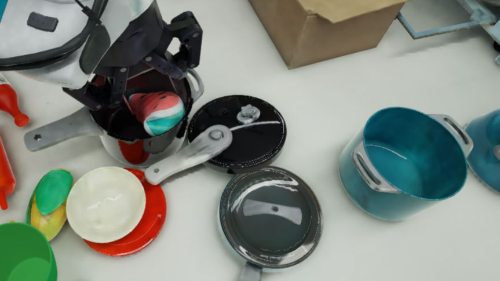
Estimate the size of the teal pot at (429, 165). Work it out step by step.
Actual span ≈ 13.0 cm
Opposite edges: (393, 220), (414, 109)
Apparent span = √((414 - 393)² + (220 - 109)²) = 113 px
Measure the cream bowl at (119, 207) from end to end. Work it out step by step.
Actual span ≈ 8.2 cm
Opposite edges: (76, 233), (134, 175)
Apparent span = √((134 - 76)² + (233 - 175)²) = 82 px
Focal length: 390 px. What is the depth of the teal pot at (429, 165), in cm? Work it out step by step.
Depth = focal length · actual span / apparent span = 390 · 13.0 / 113 = 44.9 cm
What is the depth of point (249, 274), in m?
0.394
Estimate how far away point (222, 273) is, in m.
0.415
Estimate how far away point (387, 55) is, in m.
0.606
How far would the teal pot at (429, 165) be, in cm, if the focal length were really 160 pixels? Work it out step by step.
Depth = focal length · actual span / apparent span = 160 · 13.0 / 113 = 18.4 cm
